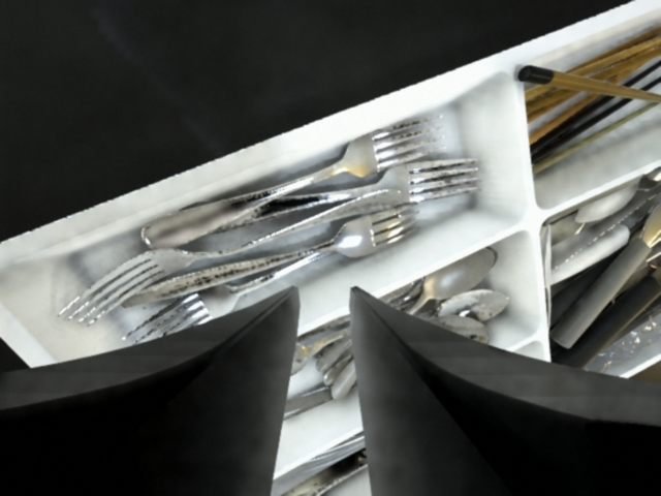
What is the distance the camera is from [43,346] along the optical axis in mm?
122

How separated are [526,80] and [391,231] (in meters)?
0.10

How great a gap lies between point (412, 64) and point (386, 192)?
83mm

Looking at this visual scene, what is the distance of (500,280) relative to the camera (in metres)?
0.21

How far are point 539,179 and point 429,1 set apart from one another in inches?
5.77

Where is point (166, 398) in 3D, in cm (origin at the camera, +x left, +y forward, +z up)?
(1.5, 2.4, -1.4)

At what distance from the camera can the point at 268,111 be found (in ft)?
0.52

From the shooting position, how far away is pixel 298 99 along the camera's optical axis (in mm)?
159

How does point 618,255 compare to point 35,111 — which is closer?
point 35,111

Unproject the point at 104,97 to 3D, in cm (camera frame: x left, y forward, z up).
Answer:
(11.8, 13.8, 7.9)

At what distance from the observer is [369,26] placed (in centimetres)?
15.7

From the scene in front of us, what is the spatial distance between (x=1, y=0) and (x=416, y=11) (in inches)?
8.22

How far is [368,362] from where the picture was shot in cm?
6.1

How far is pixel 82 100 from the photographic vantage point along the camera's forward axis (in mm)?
137

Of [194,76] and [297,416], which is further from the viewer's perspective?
[297,416]

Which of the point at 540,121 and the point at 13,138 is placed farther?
the point at 540,121

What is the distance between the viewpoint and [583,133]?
0.680 ft
